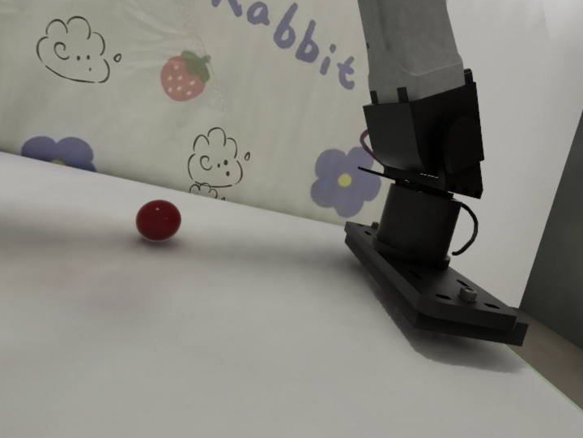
Operator: Grasp planning: width of the red ball at <159, 217>, in centimeters? Round it. Tell me briefly.
Robot: To grasp the red ball at <159, 217>, the gripper must open about 3 centimeters.
Operator: How far back from the lens is the red ball at <159, 217>, in centimeters? Round it. Tell me briefly.
Robot: In camera coordinates, the red ball at <159, 217> has a depth of 27 centimeters.
